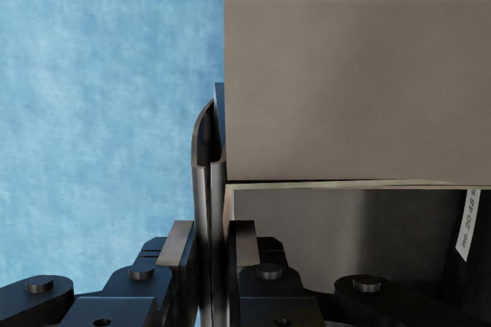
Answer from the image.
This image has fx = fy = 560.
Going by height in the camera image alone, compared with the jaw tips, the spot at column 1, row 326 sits lower.
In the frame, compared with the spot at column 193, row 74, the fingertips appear lower.
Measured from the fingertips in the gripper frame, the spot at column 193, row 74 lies 11 millimetres left, 48 millimetres up and 81 millimetres forward.
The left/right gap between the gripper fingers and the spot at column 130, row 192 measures 40 millimetres left.
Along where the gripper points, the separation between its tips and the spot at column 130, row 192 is 92 millimetres.
